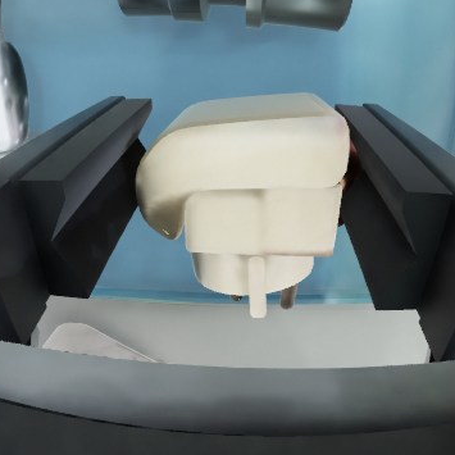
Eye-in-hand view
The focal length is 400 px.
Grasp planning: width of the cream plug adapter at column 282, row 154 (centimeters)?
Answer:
4.7 centimeters
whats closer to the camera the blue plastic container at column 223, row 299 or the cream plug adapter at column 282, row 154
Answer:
The cream plug adapter
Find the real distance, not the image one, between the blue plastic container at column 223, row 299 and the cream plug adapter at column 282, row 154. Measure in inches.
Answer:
3.8 inches
